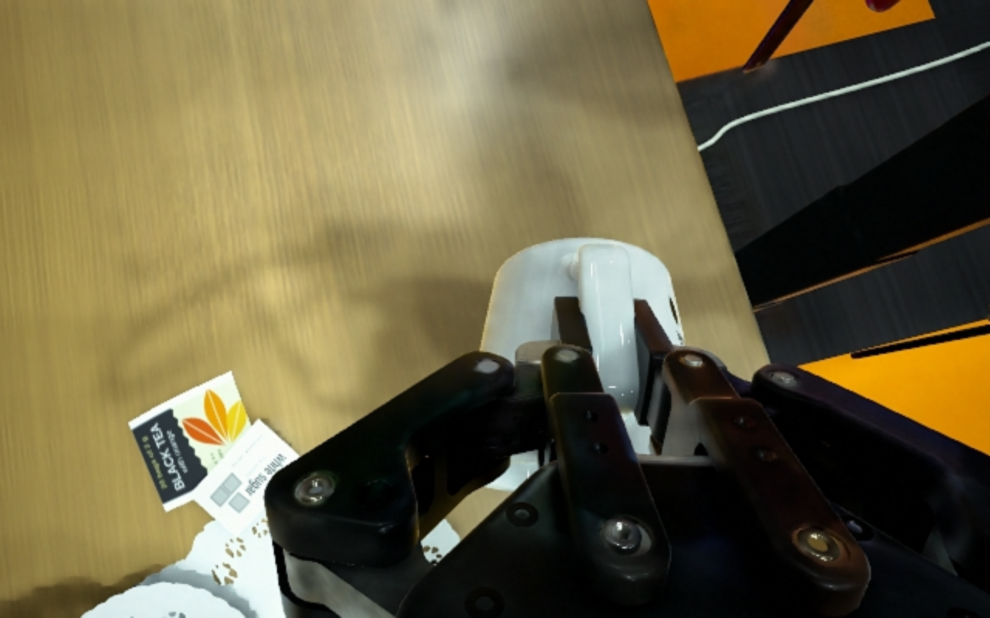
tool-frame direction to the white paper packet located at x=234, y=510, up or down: down
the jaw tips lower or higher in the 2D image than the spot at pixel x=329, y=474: higher
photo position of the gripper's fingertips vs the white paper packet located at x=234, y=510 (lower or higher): higher
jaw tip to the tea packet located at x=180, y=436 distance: 26.1 cm
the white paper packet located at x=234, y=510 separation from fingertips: 24.3 cm
